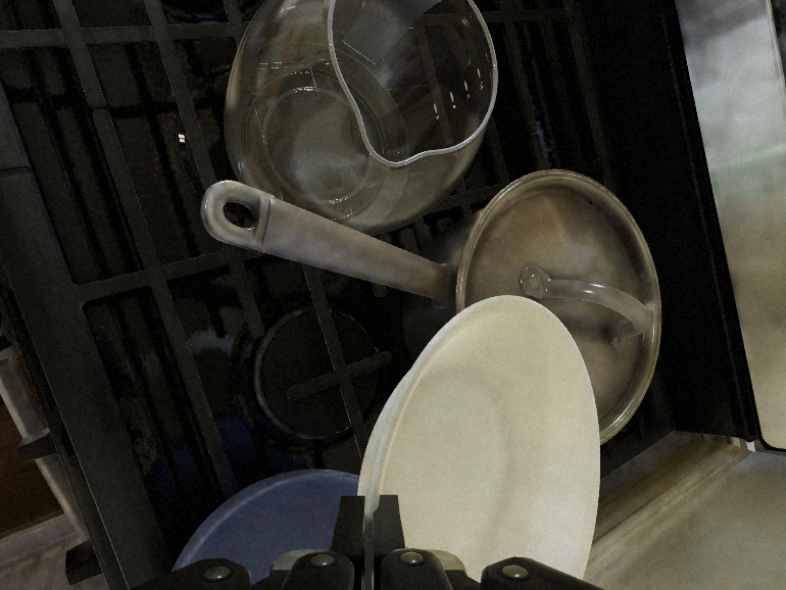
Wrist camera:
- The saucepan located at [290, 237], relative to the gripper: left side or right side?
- Left.
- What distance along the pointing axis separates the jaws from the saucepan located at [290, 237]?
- ~11 cm.
